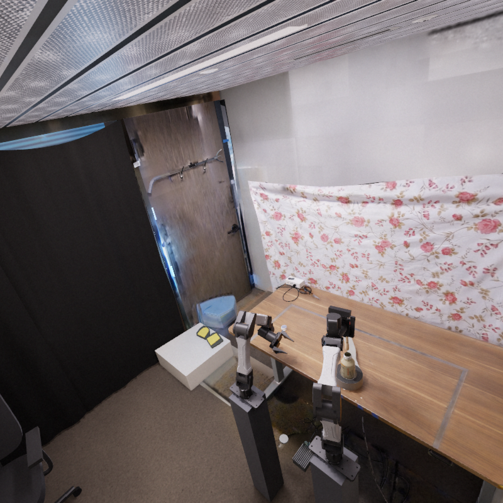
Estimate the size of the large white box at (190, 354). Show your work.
True size ≈ 60.2 cm
Edges: (170, 373), (217, 332)
Apparent size = √((217 - 170)² + (373 - 332)²) = 62 px
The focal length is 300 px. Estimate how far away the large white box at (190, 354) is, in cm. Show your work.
Depth = focal length · true size / apparent size = 300 · 60.2 / 62 = 291.3 cm
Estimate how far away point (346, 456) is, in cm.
123.1
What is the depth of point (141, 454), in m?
2.319
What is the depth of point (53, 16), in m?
0.455
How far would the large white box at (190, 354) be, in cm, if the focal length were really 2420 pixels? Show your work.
Depth = focal length · true size / apparent size = 2420 · 60.2 / 62 = 2349.7 cm
